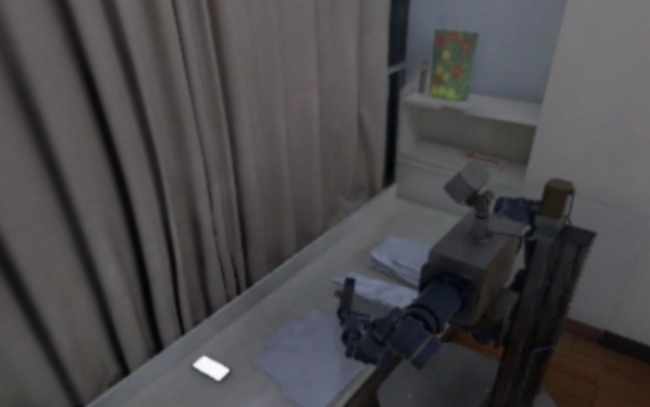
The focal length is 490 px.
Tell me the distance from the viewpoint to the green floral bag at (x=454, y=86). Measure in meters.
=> I'd say 2.64 metres.
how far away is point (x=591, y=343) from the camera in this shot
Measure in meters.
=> Its depth is about 2.54 metres.
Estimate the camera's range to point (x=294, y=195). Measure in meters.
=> 2.31 metres or so.
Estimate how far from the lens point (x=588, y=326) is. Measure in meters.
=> Roughly 2.53 metres.
